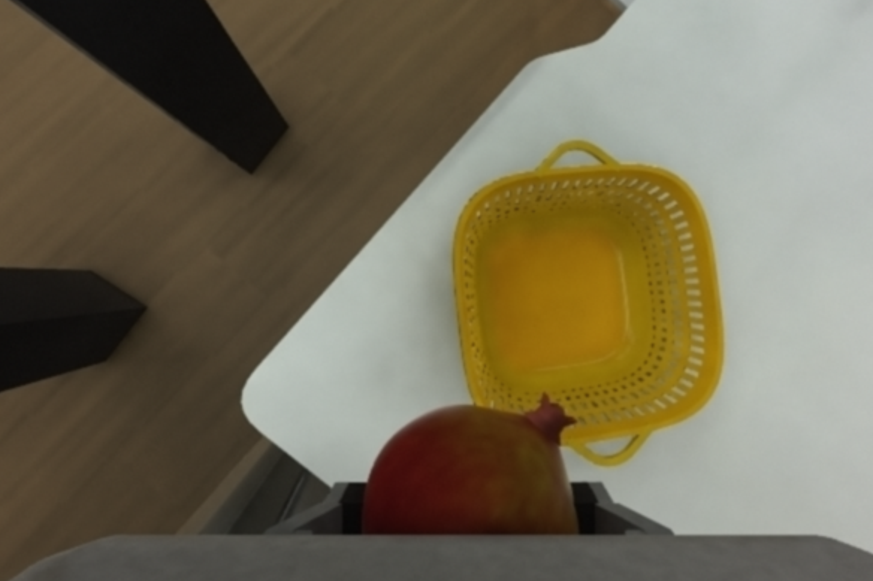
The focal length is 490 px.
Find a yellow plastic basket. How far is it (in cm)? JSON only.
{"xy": [567, 315], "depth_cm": 42.6}
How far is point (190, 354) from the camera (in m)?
1.064
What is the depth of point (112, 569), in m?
0.108
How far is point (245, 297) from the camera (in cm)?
108.7
